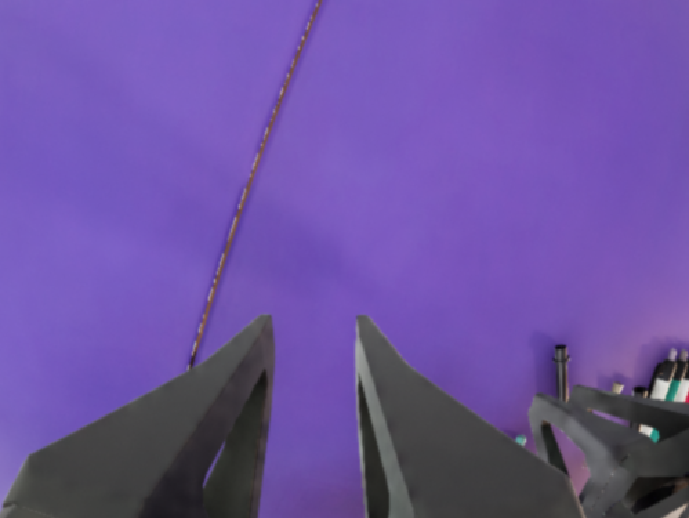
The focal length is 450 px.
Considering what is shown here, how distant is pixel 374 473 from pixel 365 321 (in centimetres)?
3.6

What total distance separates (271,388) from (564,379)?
20.2 cm

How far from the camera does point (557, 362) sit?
0.24m

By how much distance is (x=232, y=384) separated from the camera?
7.5 cm

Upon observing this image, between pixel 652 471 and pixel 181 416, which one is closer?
pixel 181 416

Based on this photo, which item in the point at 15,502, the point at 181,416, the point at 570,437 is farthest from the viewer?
the point at 570,437

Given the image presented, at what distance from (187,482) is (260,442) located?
46 millimetres

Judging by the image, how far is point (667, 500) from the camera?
100 millimetres

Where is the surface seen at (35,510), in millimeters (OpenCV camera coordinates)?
(-33, 29, 36)

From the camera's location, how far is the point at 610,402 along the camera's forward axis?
7.07 inches

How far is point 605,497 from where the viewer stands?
0.12 metres

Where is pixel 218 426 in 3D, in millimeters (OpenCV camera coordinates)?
(-20, 27, 67)

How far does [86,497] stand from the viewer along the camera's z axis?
0.04 metres

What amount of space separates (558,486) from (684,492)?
0.12 m

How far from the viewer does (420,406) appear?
0.06 metres

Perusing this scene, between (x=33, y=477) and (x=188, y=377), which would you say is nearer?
(x=33, y=477)

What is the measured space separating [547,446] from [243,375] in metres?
0.16

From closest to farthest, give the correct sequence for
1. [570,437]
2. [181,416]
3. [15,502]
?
[15,502] → [181,416] → [570,437]

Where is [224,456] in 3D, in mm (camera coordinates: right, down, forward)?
(-27, 45, 93)

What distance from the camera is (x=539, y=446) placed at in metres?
0.19

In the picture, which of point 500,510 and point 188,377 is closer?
point 500,510

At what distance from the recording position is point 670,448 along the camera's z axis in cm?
12.2

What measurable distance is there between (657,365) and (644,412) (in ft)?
0.49
